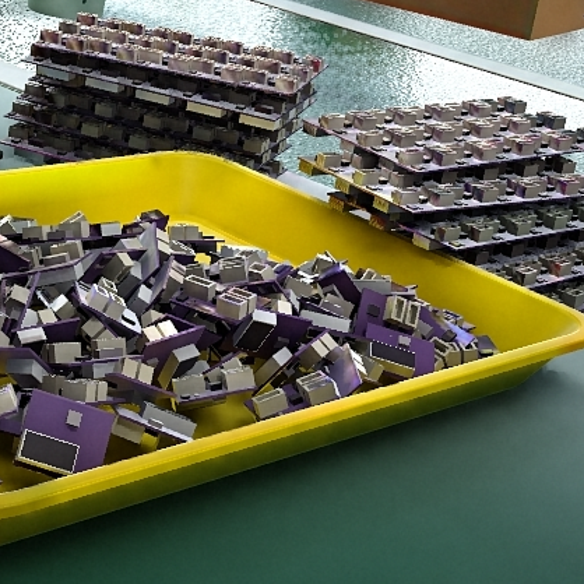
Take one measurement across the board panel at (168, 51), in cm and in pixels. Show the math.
Actual size ≈ 14.6 cm
Edge pixels: (43, 28), (312, 78)
Size in pixels = √((312 − 43)² + (78 − 28)²) = 274 px
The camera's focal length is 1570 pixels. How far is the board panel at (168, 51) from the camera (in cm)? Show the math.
Distance from the camera = focal length × actual size / size in pixels = 1570 × 14.6 / 274 = 83.7 cm
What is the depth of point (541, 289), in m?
0.742
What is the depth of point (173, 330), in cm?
56.1
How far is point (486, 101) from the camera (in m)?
0.835
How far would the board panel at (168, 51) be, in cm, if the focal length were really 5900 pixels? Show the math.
Distance from the camera = focal length × actual size / size in pixels = 5900 × 14.6 / 274 = 314.4 cm
